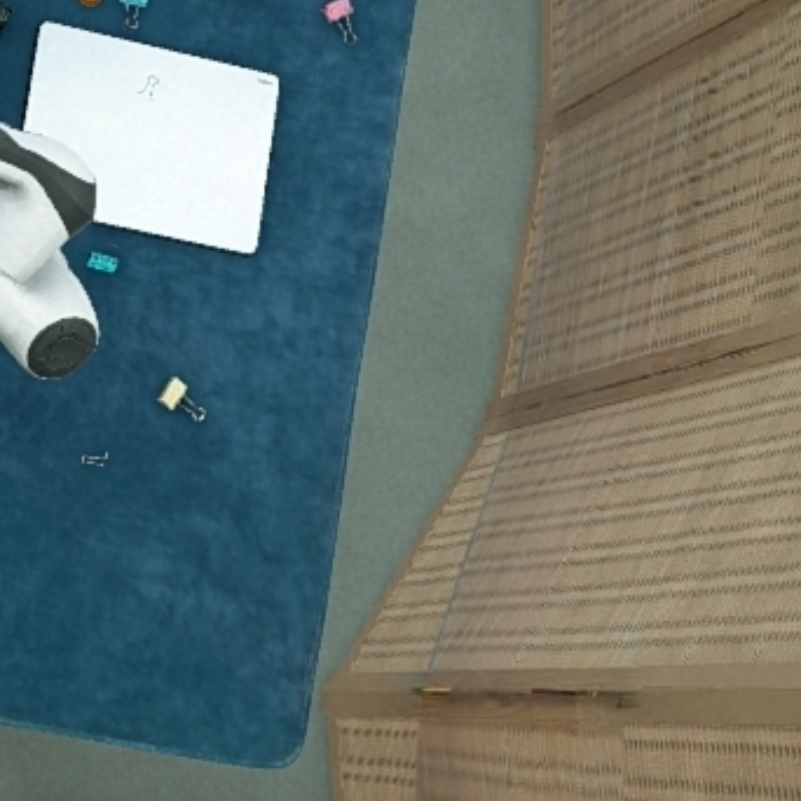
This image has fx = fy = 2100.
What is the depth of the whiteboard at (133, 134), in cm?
249.7
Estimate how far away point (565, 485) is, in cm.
285.9
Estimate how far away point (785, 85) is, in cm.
268.5
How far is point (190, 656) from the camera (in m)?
2.369
